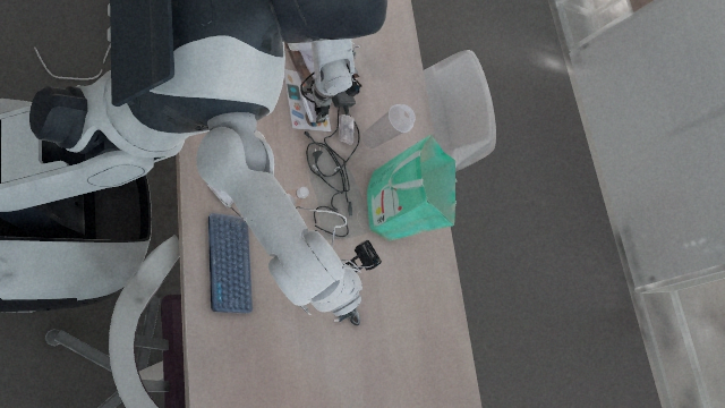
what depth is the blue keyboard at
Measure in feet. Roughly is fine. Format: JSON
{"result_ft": 6}
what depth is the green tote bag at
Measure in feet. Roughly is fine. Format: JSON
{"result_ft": 7}
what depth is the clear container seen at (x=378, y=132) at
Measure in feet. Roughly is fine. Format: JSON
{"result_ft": 7}
